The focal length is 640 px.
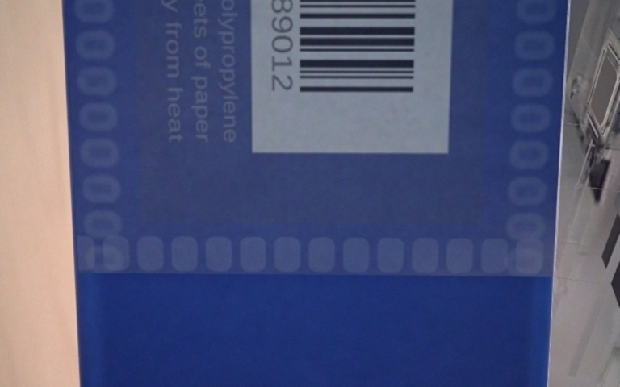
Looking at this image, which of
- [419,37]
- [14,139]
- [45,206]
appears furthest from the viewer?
[45,206]

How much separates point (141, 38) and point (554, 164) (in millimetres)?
30

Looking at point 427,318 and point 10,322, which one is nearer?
point 427,318

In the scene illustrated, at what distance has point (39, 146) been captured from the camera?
1.430ft

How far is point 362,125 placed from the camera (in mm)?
44

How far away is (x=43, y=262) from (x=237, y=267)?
0.458 meters

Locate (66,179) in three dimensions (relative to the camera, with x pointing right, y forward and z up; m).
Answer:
(-0.182, 0.479, 0.011)

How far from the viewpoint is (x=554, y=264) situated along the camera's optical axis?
0.151 ft

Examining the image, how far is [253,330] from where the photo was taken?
0.047 m

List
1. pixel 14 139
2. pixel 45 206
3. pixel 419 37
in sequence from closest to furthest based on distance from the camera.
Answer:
1. pixel 419 37
2. pixel 14 139
3. pixel 45 206

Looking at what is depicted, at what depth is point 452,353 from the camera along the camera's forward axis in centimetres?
4.7

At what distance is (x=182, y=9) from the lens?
4.3 centimetres

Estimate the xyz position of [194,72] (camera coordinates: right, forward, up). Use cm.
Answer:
(-0.8, 4.4, 0.8)

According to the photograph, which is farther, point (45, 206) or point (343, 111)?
point (45, 206)

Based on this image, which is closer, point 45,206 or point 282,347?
point 282,347

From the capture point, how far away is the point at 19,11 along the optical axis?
394 millimetres

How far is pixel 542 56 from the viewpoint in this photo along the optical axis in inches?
1.71

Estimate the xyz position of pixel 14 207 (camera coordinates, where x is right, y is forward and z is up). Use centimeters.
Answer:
(-19.3, 41.6, -0.9)

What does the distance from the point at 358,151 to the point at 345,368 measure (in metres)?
0.016

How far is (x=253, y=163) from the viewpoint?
0.045 m
